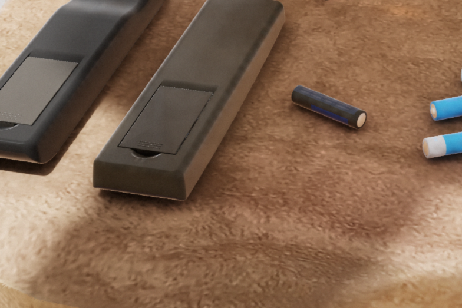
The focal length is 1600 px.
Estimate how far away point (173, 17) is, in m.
0.939
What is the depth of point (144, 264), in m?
0.737
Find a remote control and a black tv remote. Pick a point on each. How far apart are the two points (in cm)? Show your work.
Remote control: at (203, 58), depth: about 86.1 cm
Black tv remote: at (91, 40), depth: about 87.0 cm
Gap in the image plane: about 6.2 cm
Depth gap = 87.0 - 86.1 = 0.9 cm
Straight-line distance = sqrt(gap in the image plane^2 + depth gap^2) = sqrt(6.2^2 + 0.9^2) = 6.3 cm
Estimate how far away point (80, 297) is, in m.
0.726
